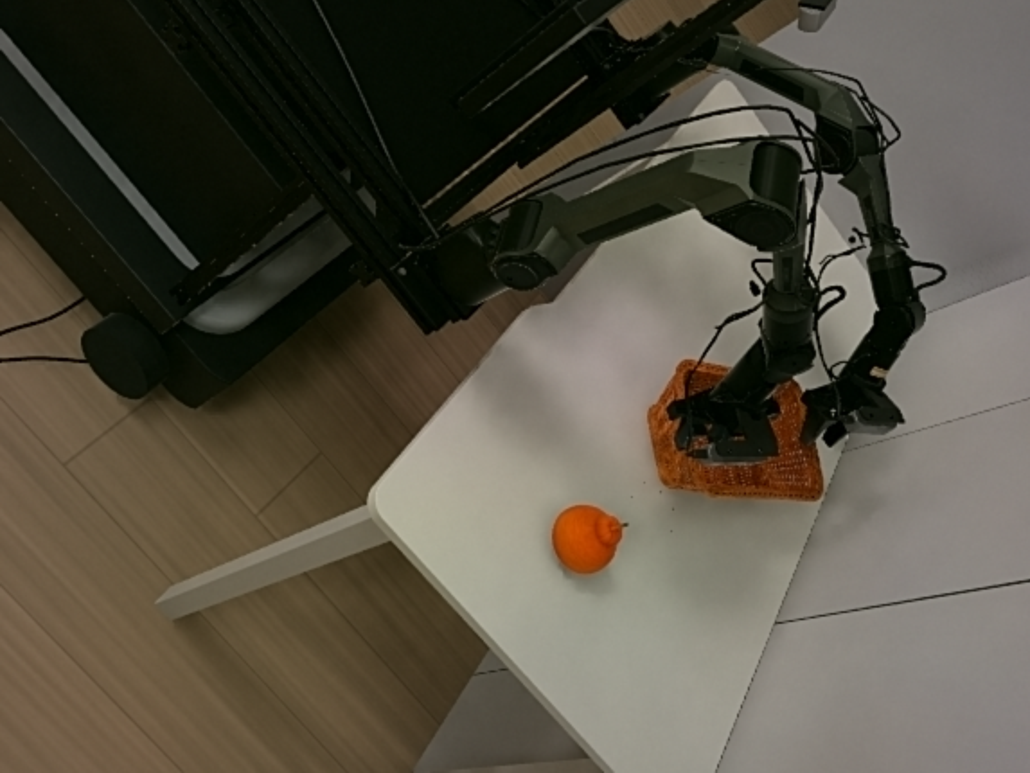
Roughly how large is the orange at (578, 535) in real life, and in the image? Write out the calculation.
Actual size ≈ 8.4 cm
Opposite edges: (553, 523), (614, 553)
Size in the image = √((614 - 553)² + (553 - 523)²) = 68 px
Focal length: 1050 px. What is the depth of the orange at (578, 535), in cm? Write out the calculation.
Depth = focal length · actual size / size in the image = 1050 · 8.4 / 68 = 129.7 cm
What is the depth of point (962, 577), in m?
1.38
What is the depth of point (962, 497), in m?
1.52
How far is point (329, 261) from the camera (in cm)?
192.1
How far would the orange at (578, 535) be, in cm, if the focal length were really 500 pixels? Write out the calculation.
Depth = focal length · actual size / size in the image = 500 · 8.4 / 68 = 61.8 cm
